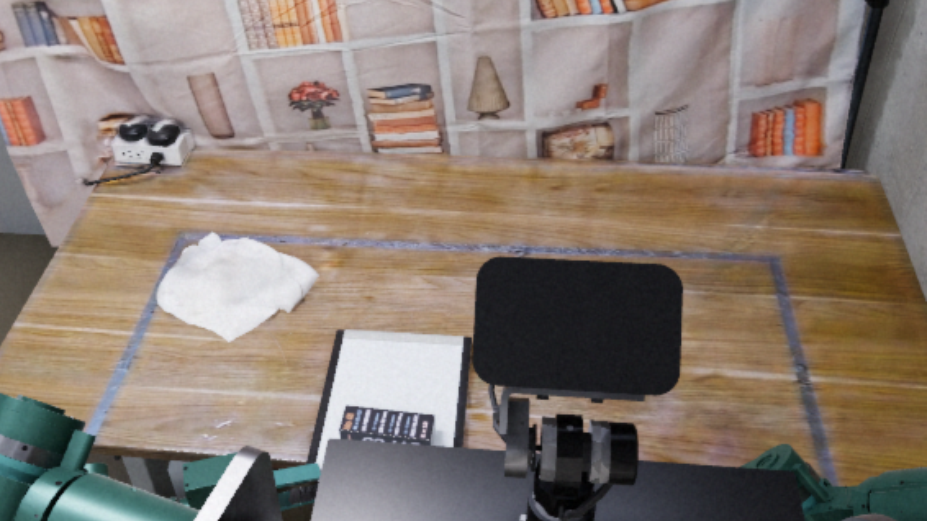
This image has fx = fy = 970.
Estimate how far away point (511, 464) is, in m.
0.53
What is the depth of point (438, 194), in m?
1.83
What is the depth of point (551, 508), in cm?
55.2
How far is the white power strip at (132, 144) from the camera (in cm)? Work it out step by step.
Real size ~ 10.9 cm
Edge pixels: (129, 123), (138, 175)
Size in the image = sqrt((138 - 129)**2 + (175 - 123)**2) = 53 px
Depth = focal length * real size / size in the image = 970 * 10.9 / 53 = 199.5 cm
